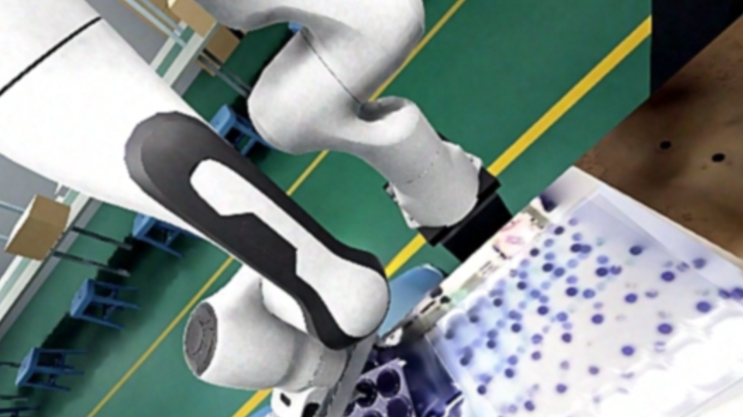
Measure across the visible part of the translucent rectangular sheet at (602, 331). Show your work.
Actual span ≈ 31.3 cm
Edges: (492, 406), (692, 270)
Span in the image = √((692 - 492)² + (406 - 270)²) = 242 px
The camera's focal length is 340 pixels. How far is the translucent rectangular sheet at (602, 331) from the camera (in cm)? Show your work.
Distance = focal length × actual span / span in the image = 340 × 31.3 / 242 = 44.0 cm
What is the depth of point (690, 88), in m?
0.509
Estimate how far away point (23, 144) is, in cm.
20.1
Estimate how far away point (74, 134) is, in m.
0.200
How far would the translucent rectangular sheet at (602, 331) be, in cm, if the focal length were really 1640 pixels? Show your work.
Distance = focal length × actual span / span in the image = 1640 × 31.3 / 242 = 212.1 cm
